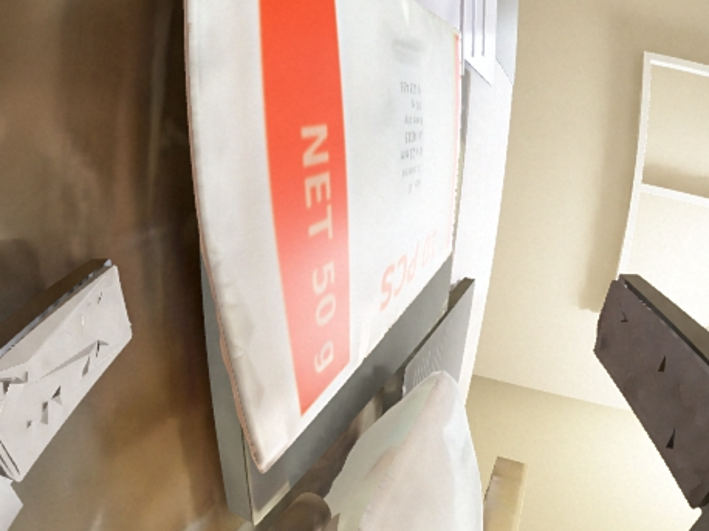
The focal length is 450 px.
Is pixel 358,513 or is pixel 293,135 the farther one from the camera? pixel 358,513
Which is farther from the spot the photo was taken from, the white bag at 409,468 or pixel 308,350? the white bag at 409,468
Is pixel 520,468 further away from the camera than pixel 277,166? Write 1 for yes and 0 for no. 1
